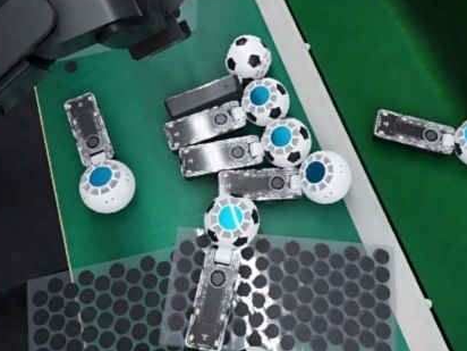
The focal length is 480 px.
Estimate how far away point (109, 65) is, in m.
0.708
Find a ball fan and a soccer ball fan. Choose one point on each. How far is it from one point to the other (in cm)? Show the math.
Ball fan: at (86, 116), depth ≈ 64.2 cm
Soccer ball fan: at (245, 64), depth ≈ 64.9 cm
Difference in the image plane ≈ 22.5 cm
Depth difference = 64.9 - 64.2 = 0.7 cm
Total distance = √(difference in the image plane² + depth difference²) = √(22.5² + 0.7²) = 22.5 cm
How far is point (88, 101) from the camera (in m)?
0.652
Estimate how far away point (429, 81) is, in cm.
71.3
